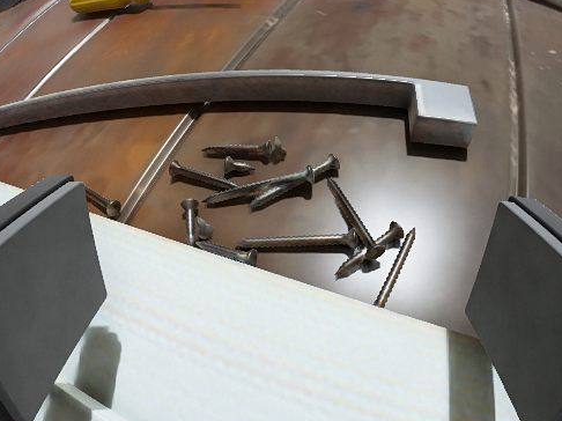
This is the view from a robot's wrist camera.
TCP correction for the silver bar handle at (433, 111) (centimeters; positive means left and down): -4.8, -2.0
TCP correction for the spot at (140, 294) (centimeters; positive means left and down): 3.9, 2.1
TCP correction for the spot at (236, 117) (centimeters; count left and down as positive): 2.2, -1.2
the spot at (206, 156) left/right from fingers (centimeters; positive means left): 3.1
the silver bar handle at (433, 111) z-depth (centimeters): 11.3
